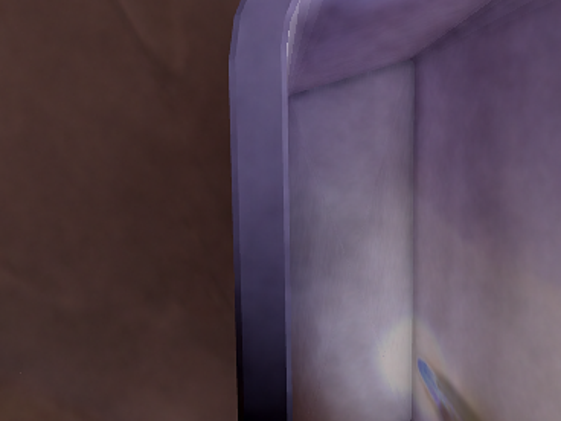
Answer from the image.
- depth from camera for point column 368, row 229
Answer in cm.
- 33.1 cm
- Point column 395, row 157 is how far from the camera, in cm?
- 32.2 cm
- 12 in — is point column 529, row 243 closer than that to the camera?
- yep
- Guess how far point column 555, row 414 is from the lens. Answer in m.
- 0.198 m
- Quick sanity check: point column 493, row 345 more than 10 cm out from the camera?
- yep
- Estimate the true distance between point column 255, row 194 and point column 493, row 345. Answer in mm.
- 213 mm
